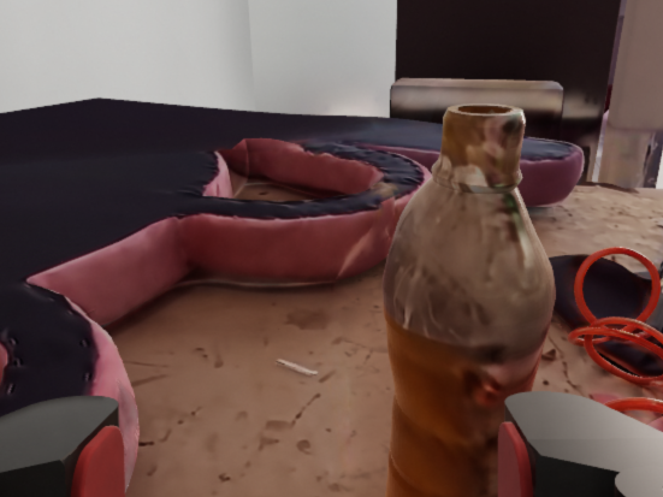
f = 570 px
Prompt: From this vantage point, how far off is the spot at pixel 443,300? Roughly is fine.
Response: 0.24 metres

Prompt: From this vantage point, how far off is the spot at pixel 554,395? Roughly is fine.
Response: 0.16 metres

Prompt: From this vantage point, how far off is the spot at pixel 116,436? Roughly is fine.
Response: 0.15 metres

